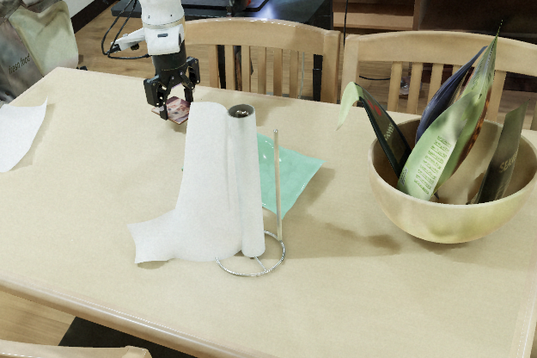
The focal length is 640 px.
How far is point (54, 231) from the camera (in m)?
1.251
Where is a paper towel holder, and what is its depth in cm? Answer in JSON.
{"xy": [278, 263], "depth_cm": 109.4}
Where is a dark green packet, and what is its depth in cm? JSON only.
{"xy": [507, 144], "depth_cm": 93.0}
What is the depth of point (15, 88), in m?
3.161
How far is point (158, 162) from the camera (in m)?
1.385
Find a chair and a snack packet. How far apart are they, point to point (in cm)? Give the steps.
Chair: pixel (287, 31), depth ≈ 158.1 cm
Snack packet: pixel (459, 121), depth ≈ 97.0 cm
Offset in the image plane ≈ 38.6 cm
Depth offset = 158.1 - 97.0 = 61.1 cm
Distance = √(offset in the image plane² + depth offset²) = √(38.6² + 61.1²) = 72.3 cm
